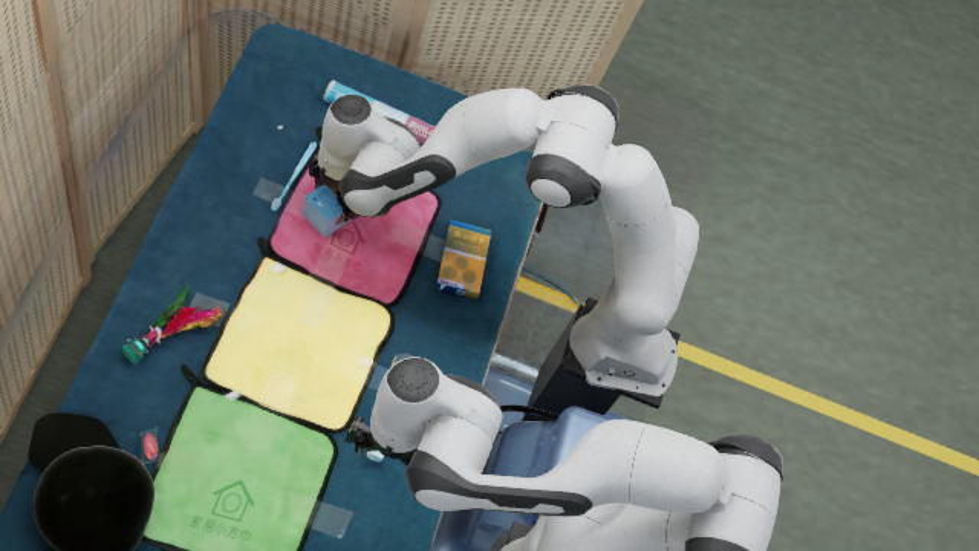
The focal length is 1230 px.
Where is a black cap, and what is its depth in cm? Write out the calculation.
Location: (89, 481)
Edge pixels: (39, 482), (152, 482)
Size in pixels = 152 − 39 = 113 px
Actual size ≈ 18.2 cm
Distance from the camera = focal length × actual size / size in pixels = 1230 × 18.2 / 113 = 198.1 cm
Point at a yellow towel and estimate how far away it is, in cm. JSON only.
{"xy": [320, 357], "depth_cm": 234.4}
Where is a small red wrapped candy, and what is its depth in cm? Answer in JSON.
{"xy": [150, 435], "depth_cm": 220.5}
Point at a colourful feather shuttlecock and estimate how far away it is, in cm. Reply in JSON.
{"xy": [207, 317], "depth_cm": 231.4}
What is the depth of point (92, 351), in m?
2.265
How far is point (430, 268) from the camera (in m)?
2.486
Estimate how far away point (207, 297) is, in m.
2.358
